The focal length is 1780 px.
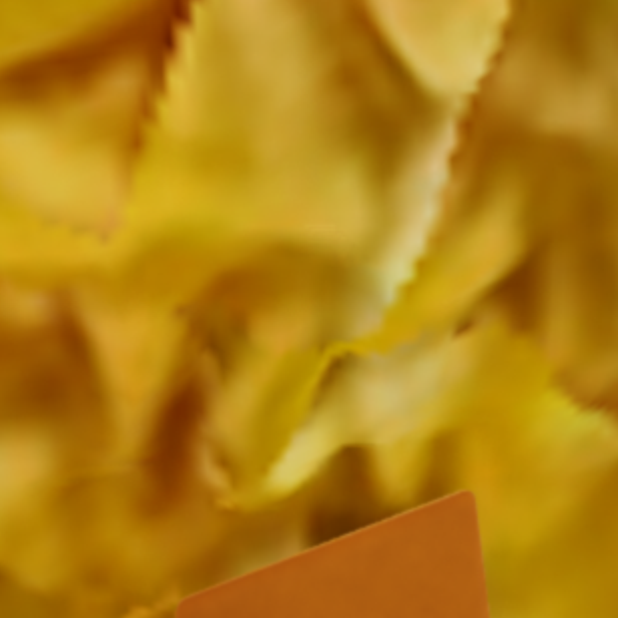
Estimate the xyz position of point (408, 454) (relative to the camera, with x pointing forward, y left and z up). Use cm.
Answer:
(19.5, -1.1, -1.6)

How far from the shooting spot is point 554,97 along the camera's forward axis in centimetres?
17.3

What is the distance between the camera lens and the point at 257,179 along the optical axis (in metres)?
0.166

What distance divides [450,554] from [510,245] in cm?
3.2

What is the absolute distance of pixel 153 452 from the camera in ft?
0.588

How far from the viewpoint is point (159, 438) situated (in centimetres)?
17.9

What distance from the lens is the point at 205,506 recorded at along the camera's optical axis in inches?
7.25

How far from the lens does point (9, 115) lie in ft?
0.517

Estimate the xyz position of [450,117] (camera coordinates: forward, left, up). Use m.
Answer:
(0.173, -0.014, 0.018)

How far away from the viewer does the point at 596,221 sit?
17.8cm

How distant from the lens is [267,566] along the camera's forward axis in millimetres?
181

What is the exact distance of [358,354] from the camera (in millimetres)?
185

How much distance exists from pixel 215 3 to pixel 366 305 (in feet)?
0.116

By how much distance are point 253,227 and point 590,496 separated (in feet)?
0.176

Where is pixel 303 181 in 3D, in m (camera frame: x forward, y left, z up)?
(0.167, 0.000, 0.012)
